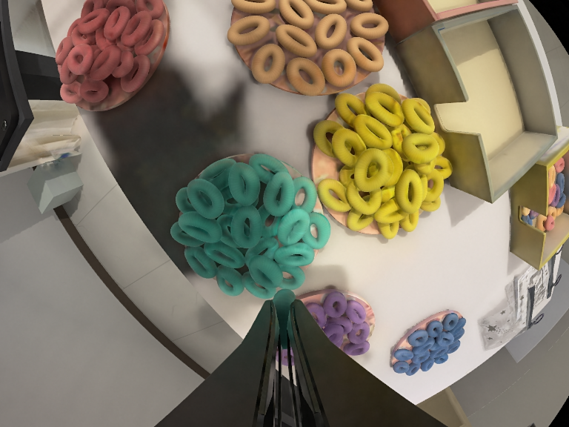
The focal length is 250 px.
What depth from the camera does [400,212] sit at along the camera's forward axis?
149mm

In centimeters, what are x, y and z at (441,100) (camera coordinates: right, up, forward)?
(10.0, 7.2, 12.2)

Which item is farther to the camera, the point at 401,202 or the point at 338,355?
the point at 401,202

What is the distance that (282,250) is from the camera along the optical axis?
156 mm

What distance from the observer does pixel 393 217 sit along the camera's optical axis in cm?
14.9

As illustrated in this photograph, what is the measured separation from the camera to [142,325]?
1.512 meters

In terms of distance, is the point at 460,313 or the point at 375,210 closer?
the point at 375,210

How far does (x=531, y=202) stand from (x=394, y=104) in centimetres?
17.5

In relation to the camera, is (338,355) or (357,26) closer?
(338,355)

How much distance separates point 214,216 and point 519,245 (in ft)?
0.985

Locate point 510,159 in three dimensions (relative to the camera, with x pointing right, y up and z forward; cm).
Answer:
(18.0, 4.3, 13.3)

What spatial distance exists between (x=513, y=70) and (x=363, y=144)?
0.572 ft

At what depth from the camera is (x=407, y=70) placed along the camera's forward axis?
0.136m

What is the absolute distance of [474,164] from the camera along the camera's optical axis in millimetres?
124

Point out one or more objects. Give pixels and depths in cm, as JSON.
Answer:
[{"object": "yellow ring", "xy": [426, 158], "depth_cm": 12.3}, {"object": "grey box", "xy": [496, 133], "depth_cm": 14.4}, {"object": "teal ring", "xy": [247, 198], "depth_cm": 14.0}, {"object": "purple ring", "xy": [354, 351], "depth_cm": 20.4}]

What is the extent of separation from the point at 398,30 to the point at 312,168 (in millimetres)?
115

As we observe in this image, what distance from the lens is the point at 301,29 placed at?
0.387 feet

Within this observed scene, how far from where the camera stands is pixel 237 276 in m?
0.168
